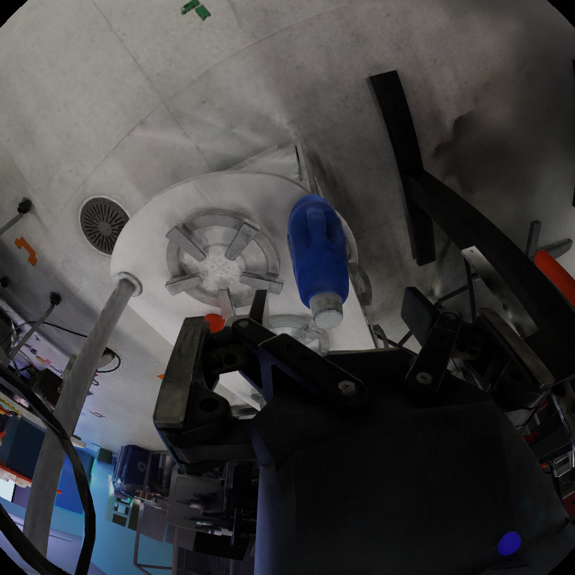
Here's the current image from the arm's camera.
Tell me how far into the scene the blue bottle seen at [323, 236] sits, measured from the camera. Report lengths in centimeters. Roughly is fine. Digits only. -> 19
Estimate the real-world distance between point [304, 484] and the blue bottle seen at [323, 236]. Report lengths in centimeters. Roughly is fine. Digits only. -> 17
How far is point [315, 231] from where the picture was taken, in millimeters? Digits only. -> 188
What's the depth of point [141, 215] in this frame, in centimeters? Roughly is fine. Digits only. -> 25
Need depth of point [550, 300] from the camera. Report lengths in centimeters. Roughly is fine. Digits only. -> 22
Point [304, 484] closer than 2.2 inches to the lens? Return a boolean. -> true
